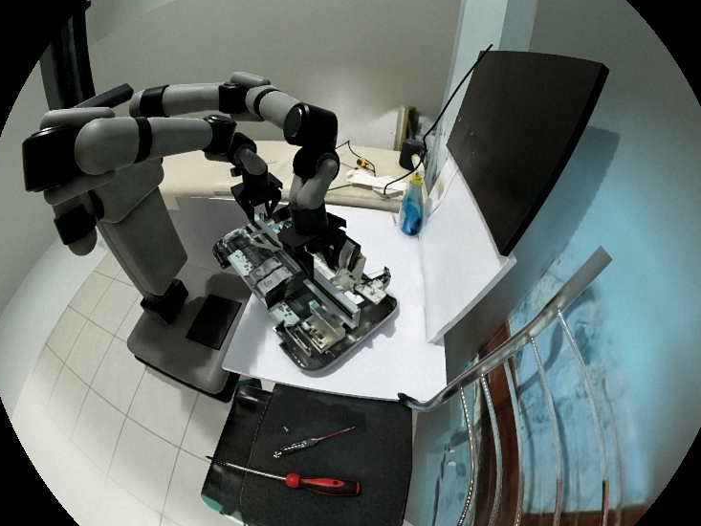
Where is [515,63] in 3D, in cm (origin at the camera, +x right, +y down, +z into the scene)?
(28.2, -34.7, 29.3)

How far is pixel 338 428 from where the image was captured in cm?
39.9

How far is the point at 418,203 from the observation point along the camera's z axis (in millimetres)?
690

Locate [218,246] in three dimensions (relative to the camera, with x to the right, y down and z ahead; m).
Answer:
(-0.368, -0.047, 0.666)

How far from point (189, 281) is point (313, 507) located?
928 mm

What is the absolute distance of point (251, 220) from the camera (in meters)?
0.558

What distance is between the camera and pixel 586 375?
14.2 centimetres

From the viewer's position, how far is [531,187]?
0.270 m

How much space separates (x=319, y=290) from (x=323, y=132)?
30.2 centimetres

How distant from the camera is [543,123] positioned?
0.242m

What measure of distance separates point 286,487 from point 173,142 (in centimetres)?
56.1

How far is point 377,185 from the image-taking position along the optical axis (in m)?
0.844

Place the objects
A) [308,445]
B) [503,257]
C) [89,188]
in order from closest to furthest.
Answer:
[89,188]
[503,257]
[308,445]

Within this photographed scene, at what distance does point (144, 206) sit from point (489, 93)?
81.1cm

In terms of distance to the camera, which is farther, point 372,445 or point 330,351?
point 330,351

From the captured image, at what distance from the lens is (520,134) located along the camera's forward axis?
296 mm

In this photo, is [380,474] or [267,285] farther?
[267,285]
